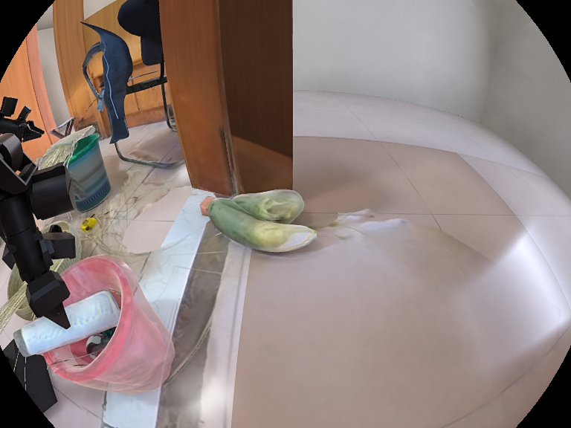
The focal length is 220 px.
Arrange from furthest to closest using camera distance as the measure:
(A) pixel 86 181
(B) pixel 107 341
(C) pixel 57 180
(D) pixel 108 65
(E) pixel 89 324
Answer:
1. (A) pixel 86 181
2. (D) pixel 108 65
3. (B) pixel 107 341
4. (E) pixel 89 324
5. (C) pixel 57 180

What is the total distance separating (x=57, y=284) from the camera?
14.0 centimetres

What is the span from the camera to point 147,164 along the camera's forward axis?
35.50 inches

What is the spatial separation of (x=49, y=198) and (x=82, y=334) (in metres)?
0.224

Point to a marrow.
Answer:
[276, 208]

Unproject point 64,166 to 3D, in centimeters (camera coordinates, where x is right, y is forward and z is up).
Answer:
(-27.6, 16.4, 6.0)

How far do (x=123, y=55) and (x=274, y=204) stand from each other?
763 millimetres

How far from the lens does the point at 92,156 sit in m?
0.601

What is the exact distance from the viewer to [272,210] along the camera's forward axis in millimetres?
513

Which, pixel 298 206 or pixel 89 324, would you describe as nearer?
pixel 89 324

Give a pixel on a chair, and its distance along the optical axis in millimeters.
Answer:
[150,44], 539 millimeters

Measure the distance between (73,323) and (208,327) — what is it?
266 mm

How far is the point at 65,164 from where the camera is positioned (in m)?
0.168

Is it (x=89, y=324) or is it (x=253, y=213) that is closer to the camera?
(x=89, y=324)

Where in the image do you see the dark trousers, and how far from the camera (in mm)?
(112, 50), 422 mm

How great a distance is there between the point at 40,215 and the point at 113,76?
635 millimetres

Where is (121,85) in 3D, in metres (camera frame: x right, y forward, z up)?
(-0.564, 0.499, 0.443)

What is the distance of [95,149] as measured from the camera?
24.22 inches

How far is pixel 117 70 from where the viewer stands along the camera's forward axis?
1.546 feet

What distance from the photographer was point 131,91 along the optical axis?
0.682 m

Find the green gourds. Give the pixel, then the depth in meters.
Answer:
(270, 236), 0.485 meters
